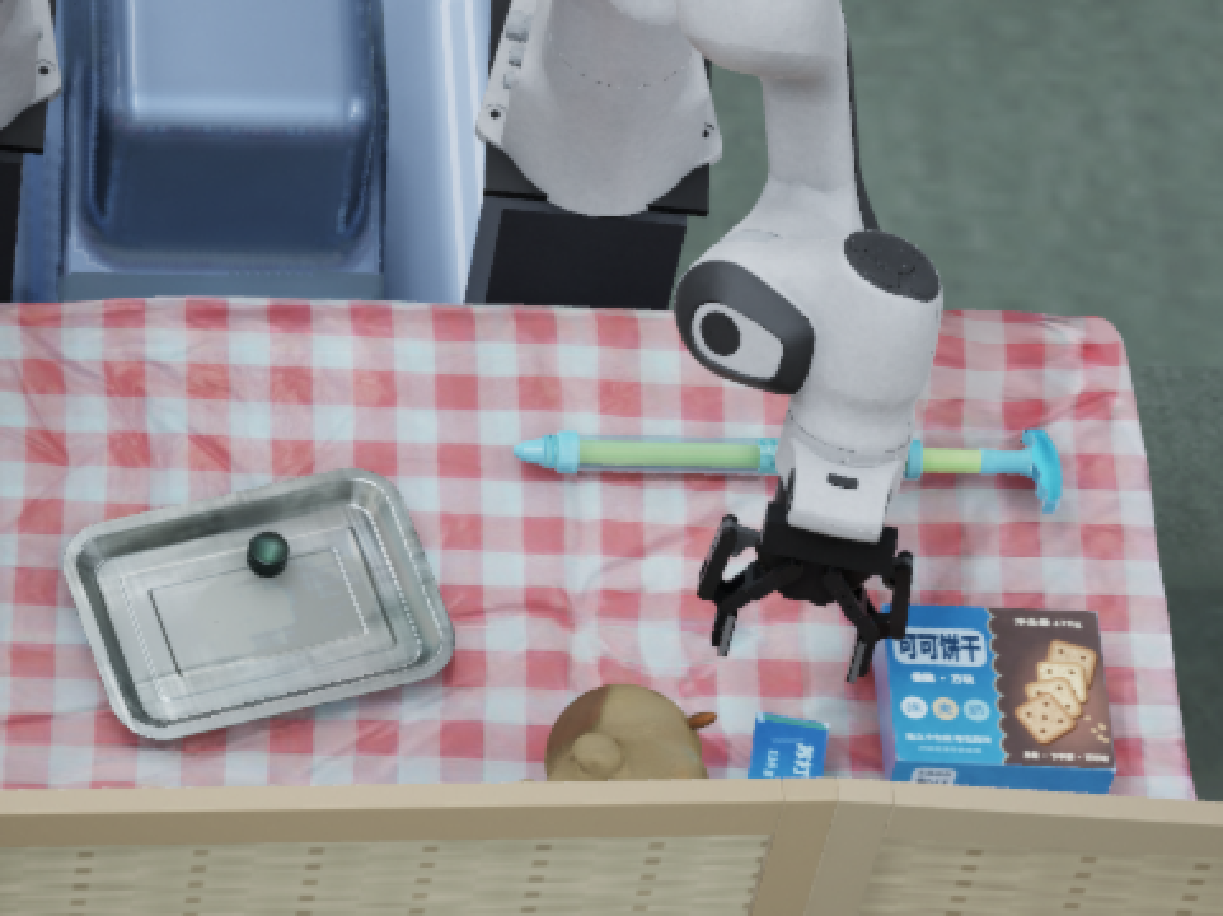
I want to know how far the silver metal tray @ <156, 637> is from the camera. Roughly 14.7 feet from the viewpoint.
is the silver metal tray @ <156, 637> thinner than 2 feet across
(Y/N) Y
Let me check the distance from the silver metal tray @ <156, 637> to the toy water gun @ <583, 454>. About 1.1 feet apart.
